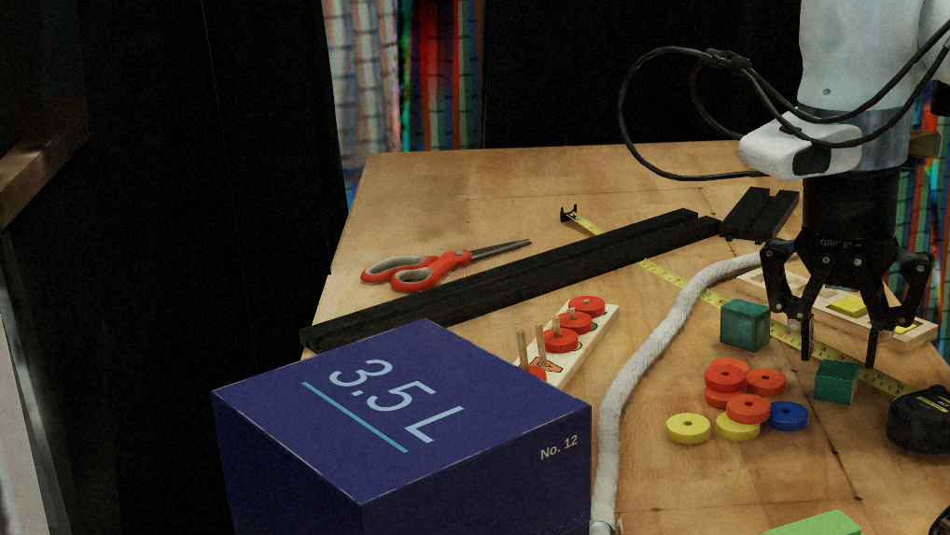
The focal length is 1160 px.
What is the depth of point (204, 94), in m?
1.184
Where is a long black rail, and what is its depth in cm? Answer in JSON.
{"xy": [682, 232], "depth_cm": 132.9}
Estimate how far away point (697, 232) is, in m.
1.340
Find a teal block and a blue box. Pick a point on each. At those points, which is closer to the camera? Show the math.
Teal block: pixel (829, 387), depth ≈ 99.3 cm
Blue box: pixel (411, 452), depth ≈ 69.5 cm
Comparison: 69.5 < 99.3
Closer to the camera: blue box
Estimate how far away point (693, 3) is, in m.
1.714
